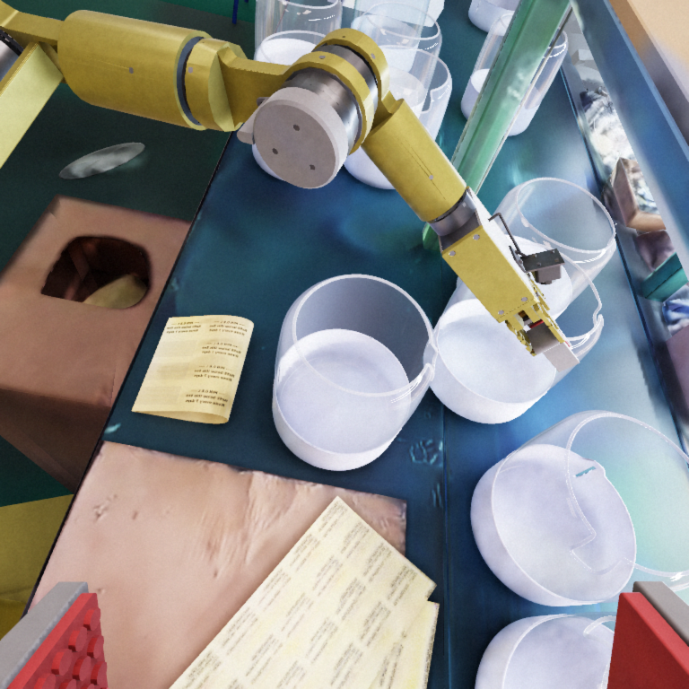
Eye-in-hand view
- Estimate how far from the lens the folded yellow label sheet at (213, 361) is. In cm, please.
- The camera is 59.7 cm from the folded yellow label sheet at (213, 361).
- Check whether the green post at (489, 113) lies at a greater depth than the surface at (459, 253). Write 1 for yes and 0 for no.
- 1
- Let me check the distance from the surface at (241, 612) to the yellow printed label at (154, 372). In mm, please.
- roughly 311 mm
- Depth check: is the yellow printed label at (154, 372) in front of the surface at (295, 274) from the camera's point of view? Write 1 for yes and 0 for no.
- 1
